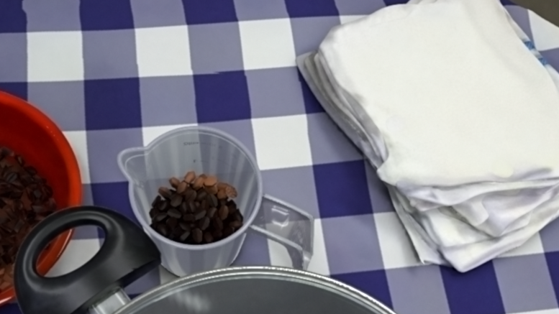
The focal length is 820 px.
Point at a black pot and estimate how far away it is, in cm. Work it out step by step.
Pixel: (87, 294)
Edge pixels: (20, 309), (135, 222)
Apparent size = sqrt((135 - 20)^2 + (309 - 222)^2) = 144 px
True size ≈ 7.9 cm
Depth = focal length * true size / apparent size = 820 * 7.9 / 144 = 45.0 cm
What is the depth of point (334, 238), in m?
0.598
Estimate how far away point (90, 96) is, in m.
0.621
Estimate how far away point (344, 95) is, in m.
0.601
